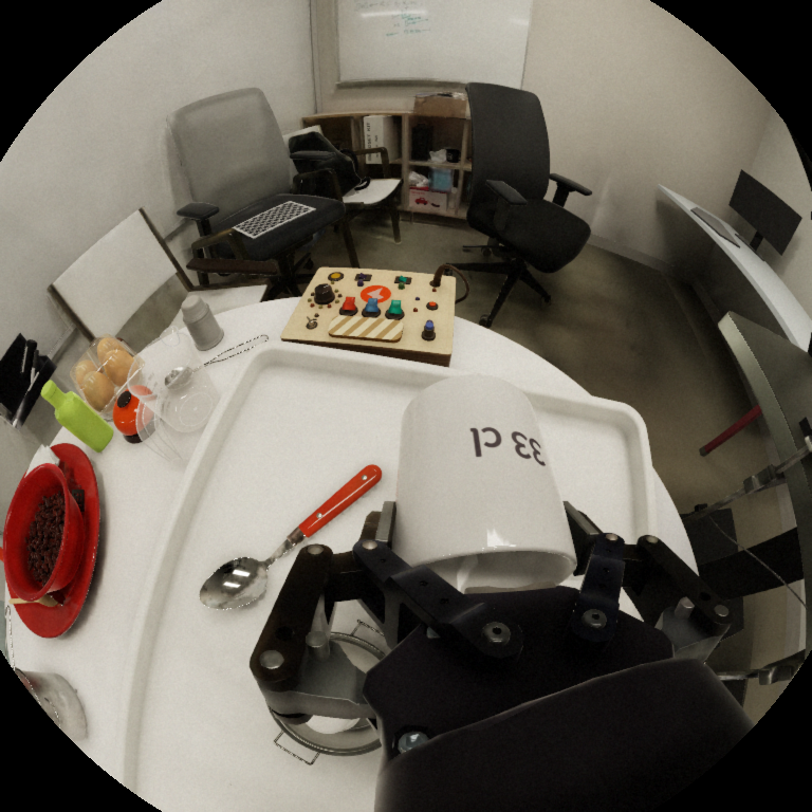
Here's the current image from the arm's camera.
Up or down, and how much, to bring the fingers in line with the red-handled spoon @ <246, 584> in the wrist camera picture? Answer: Down 102mm
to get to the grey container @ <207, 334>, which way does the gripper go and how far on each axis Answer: Left 296mm, up 112mm, forward 213mm
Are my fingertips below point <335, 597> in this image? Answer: No
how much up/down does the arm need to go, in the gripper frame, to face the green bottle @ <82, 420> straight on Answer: Up 24mm
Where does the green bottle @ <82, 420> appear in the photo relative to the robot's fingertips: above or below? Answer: Above
